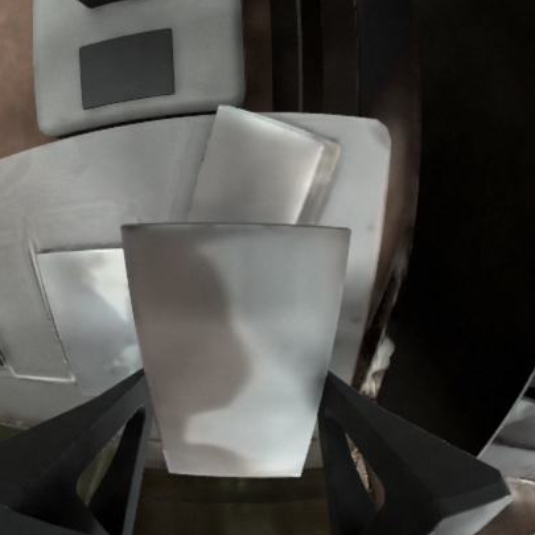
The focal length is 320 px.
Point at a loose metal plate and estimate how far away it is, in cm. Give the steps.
Position in the image: (219, 324)
Edges: (140, 349), (332, 349)
Apparent size = 332 - 140 = 192 px
Physical size ≈ 6.2 cm
Distance = focal length × physical size / apparent size = 320 × 6.2 / 192 = 10.3 cm
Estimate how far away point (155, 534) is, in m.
0.214
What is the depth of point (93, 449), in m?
0.066
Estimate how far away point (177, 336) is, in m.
0.097
